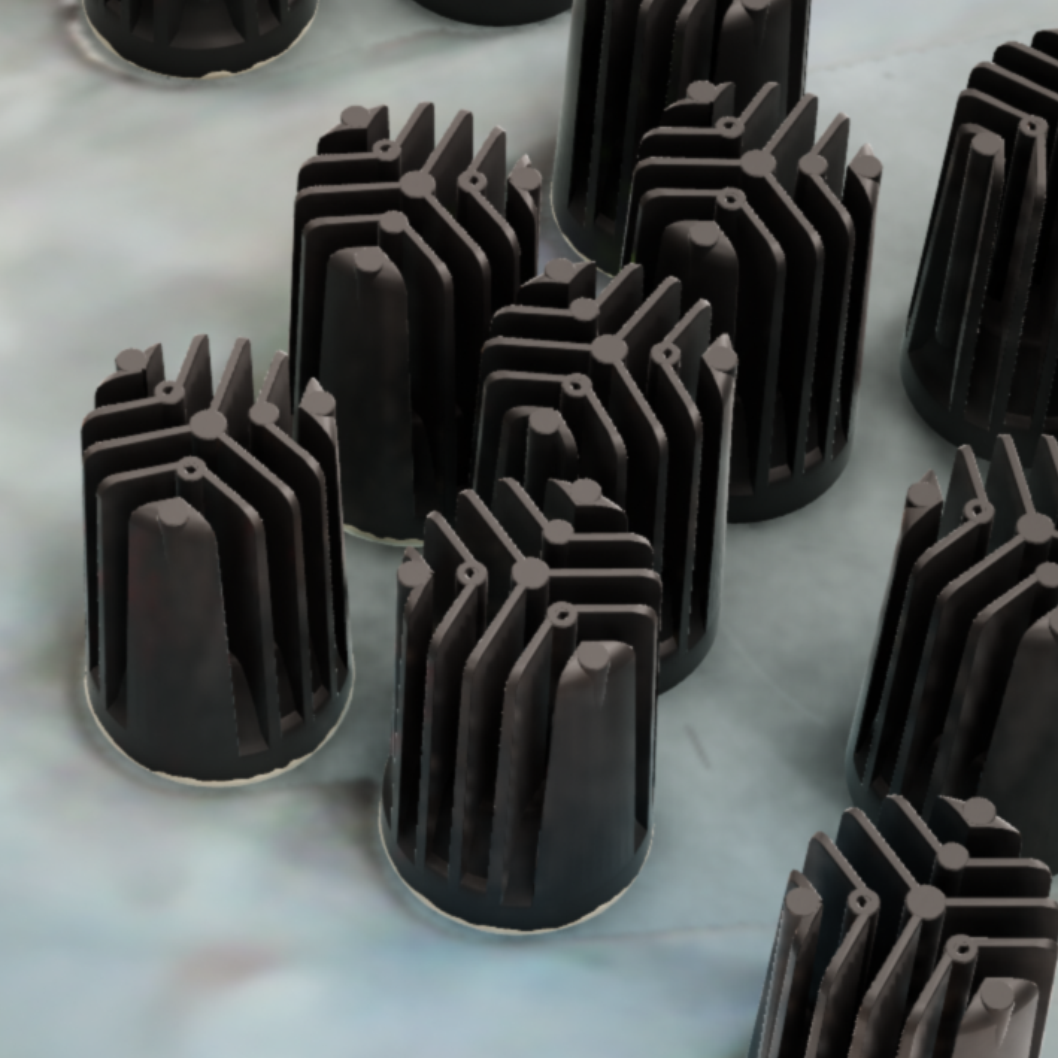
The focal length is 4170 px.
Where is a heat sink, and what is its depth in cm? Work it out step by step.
Location: (479, 724)
Endpoints: (392, 701), (657, 711)
Size in the image = √((657 − 392)² + (711 − 701)²) = 265 px
Real size ≈ 4.5 cm
Depth = focal length × real size / size in the image = 4170 × 4.5 / 265 = 70.8 cm
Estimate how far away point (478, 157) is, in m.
0.745
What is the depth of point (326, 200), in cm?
74.2
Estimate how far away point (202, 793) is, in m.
0.757
